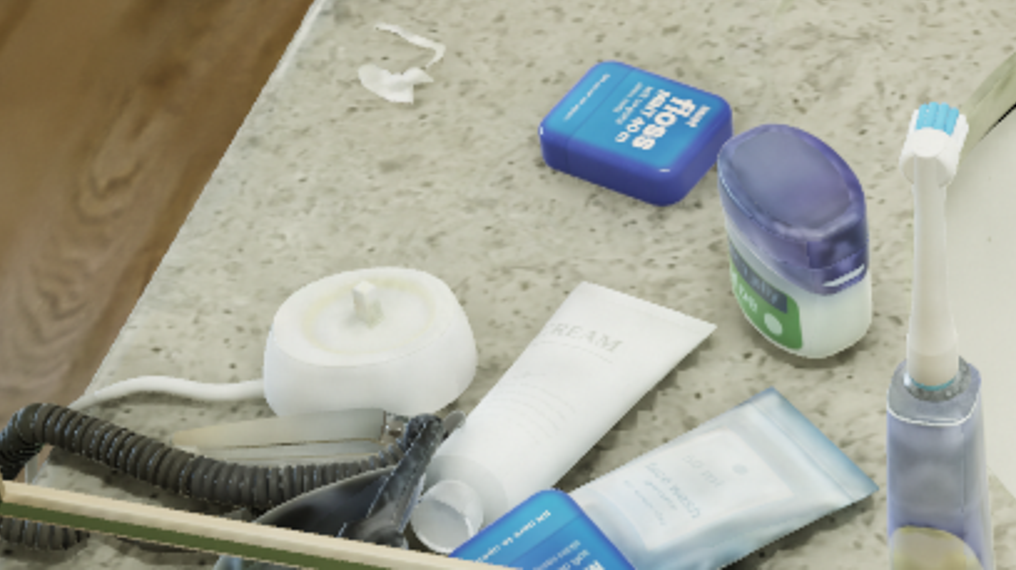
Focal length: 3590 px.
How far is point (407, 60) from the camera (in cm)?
117.2
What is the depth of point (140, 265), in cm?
232.8
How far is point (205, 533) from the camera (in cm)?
82.7
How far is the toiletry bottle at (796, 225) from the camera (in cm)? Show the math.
Physical span ≈ 6.9 cm
Opposite edges: (782, 124), (815, 358)
Apparent span = √((815 − 782)² + (358 − 124)²) = 236 px
Depth = focal length × physical span / apparent span = 3590 × 6.9 / 236 = 105.0 cm
